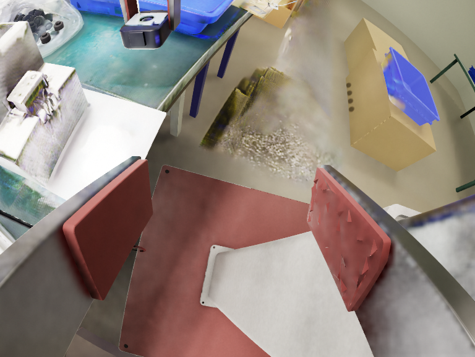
Q: Does the end effector need a leftward or rightward shift to align with the spot at pixel <77, 87>?
A: Left.
Q: To center the gripper on the black cord located at <28, 226>, go left or right?
A: Left.
Q: Question for the scene: gripper goes 23 cm ahead in its facing direction — is the spot at pixel <77, 87> still beyond it? Answer yes or no.
A: No.
Q: Along the gripper's forward direction, how far do the fingertips have left to the black cord located at <28, 226>? Round it.
A: ~4 cm.
